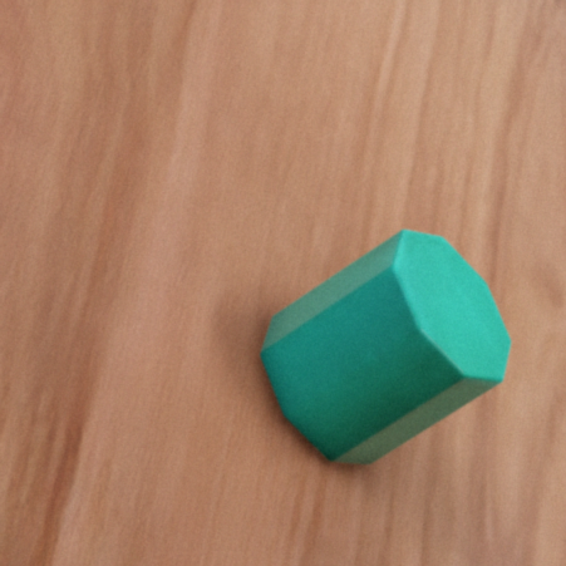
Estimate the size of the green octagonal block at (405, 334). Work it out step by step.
True span ≈ 5.5 cm
Edge pixels: (282, 412), (486, 284)
Span in the image = √((486 − 282)² + (412 − 284)²) = 241 px
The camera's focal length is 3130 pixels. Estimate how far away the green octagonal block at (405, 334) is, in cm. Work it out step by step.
Distance from the camera = focal length × true span / span in the image = 3130 × 5.5 / 241 = 71.4 cm
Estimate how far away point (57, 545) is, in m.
0.595
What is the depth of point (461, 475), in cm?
73.1
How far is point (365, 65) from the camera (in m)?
0.803
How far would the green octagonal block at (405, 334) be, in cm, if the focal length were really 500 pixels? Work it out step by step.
Distance from the camera = focal length × true span / span in the image = 500 × 5.5 / 241 = 11.4 cm
